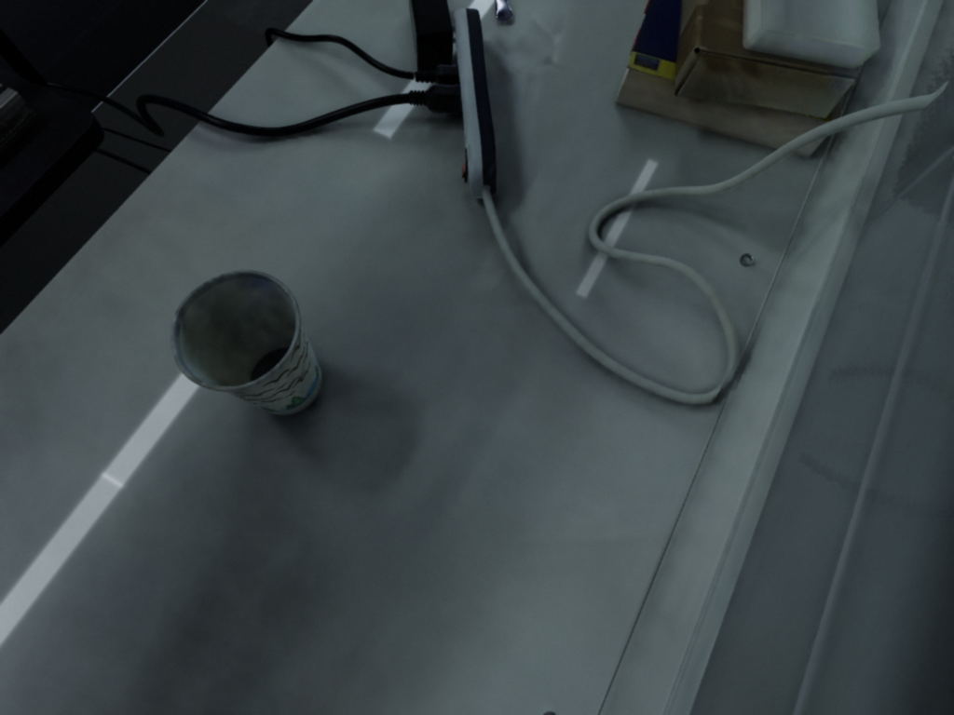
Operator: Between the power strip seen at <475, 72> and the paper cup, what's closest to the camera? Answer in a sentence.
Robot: Of the power strip seen at <475, 72> and the paper cup, the lower depth value goes to the paper cup.
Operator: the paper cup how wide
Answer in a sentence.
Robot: A gripper closing on the paper cup needs an opening of about 83 millimetres.
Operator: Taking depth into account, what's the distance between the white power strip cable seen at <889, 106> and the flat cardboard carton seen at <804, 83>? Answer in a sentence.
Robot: In the real scene, the white power strip cable seen at <889, 106> and the flat cardboard carton seen at <804, 83> are separated by 186 millimetres, point to point.
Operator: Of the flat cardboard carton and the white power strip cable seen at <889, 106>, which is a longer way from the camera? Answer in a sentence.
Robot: Between the flat cardboard carton and the white power strip cable seen at <889, 106>, the greater distance from the camera belongs to the flat cardboard carton.
